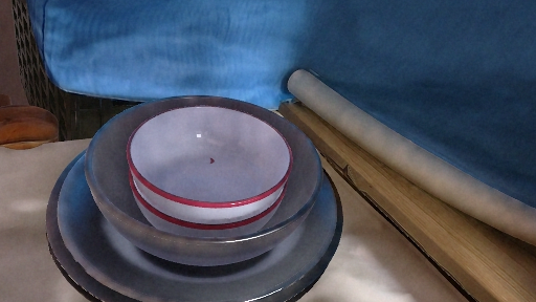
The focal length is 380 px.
A gripper closing on the white bowl near (241, 163) needs an opening of about 3.3 inches.
